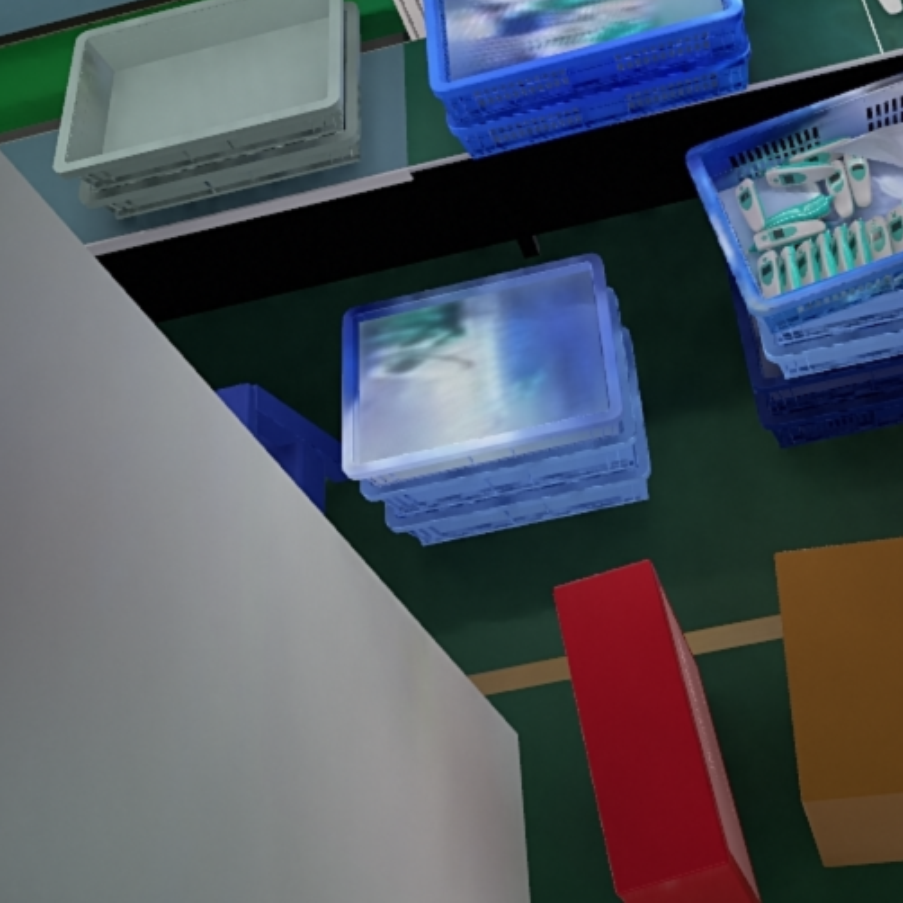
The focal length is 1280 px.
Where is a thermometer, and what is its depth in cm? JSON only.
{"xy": [777, 234], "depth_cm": 237.4}
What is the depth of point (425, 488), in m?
2.60
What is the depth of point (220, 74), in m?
2.58
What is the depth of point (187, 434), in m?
1.42
